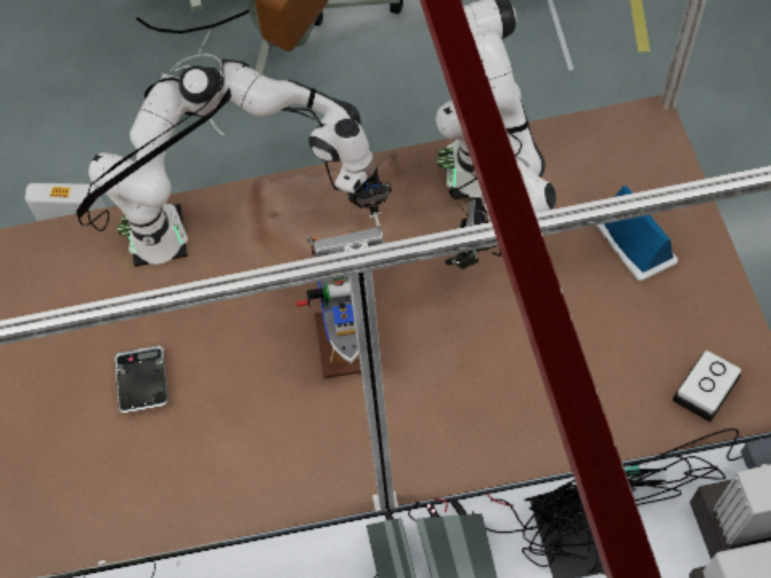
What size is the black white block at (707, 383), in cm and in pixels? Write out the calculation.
Actual size ≈ 17.4 cm
Edge pixels: (690, 410), (724, 359)
Size in pixels = √((724 - 690)² + (410 - 359)²) = 61 px
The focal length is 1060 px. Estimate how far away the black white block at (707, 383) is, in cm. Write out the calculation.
Distance = focal length × actual size / size in pixels = 1060 × 17.4 / 61 = 302.4 cm
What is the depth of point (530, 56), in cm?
452.6
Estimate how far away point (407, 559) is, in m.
2.775
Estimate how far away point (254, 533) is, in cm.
287.9
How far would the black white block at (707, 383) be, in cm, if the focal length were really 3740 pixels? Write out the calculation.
Distance = focal length × actual size / size in pixels = 3740 × 17.4 / 61 = 1066.8 cm
